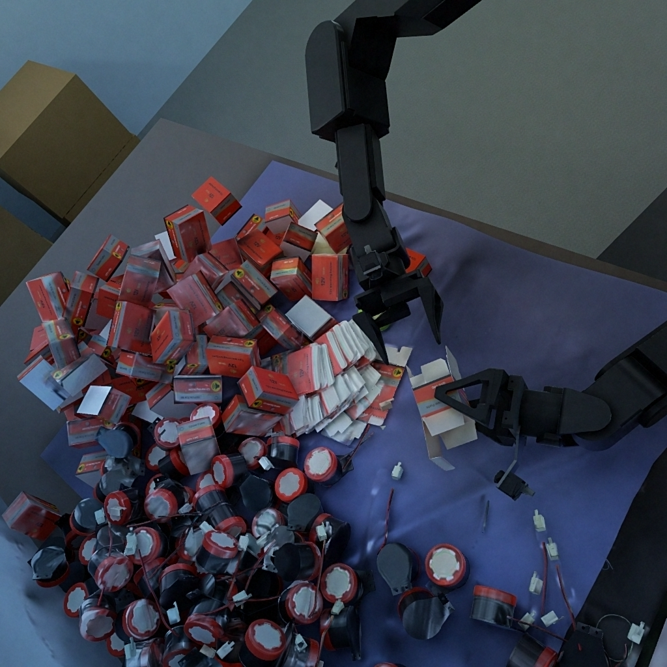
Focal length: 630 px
Is the packed box at (x=281, y=393) nearer to the camera than the buzzer at (x=449, y=573), or the other way round? -> The buzzer is nearer the lens.
the depth at the spot at pixel (x=301, y=283)? -> Close to 1147 mm.
Please report the distance between the lens and the spot at pixel (x=465, y=163). -> Looks like 2188 mm.
distance camera the spot at pixel (x=657, y=109) -> It's roughly 1964 mm from the lens.
